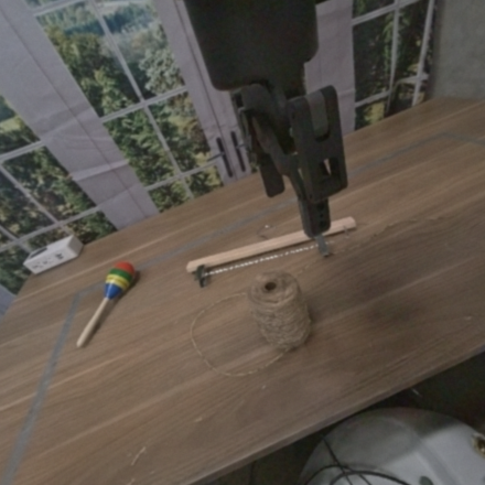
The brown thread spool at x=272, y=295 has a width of 0.066 meters.
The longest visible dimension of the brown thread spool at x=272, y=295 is 0.109 meters.
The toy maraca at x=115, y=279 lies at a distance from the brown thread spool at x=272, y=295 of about 0.402 meters.
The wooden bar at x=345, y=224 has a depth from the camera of 0.480 meters.
